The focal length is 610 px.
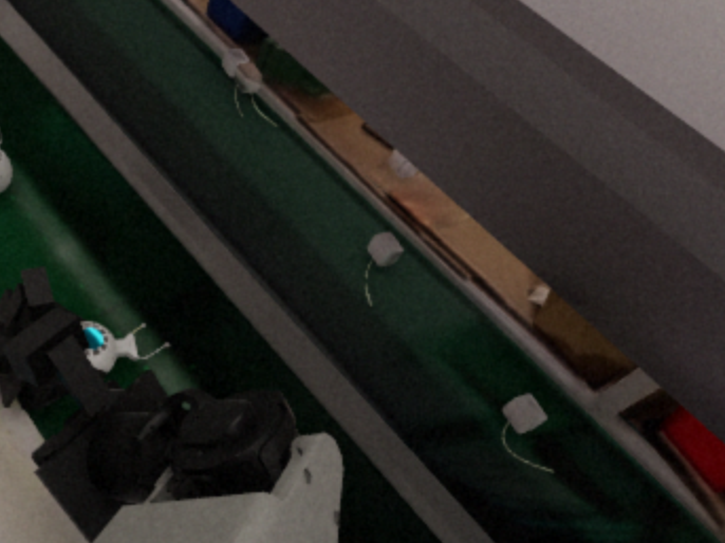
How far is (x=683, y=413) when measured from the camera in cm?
93.8

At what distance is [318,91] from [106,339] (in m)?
0.678

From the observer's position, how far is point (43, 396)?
547mm

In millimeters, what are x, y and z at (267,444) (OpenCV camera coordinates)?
(-45, 80, 270)

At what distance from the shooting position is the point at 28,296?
0.498m

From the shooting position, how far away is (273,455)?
0.272 metres

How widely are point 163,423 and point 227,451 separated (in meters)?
0.067

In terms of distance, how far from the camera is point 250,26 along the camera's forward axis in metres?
1.157

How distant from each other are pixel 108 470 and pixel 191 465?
96mm

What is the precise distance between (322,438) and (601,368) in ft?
2.486

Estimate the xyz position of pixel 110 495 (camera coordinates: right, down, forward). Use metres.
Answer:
(-0.156, 0.139, 0.344)

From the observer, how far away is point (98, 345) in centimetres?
60.4

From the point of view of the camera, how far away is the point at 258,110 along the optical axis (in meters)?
1.075

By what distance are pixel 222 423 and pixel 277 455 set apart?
0.031m

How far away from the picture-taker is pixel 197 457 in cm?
27.4

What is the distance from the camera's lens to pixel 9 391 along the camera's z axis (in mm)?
535

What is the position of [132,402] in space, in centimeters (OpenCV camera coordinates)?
(-15.5, 8.7, 37.9)
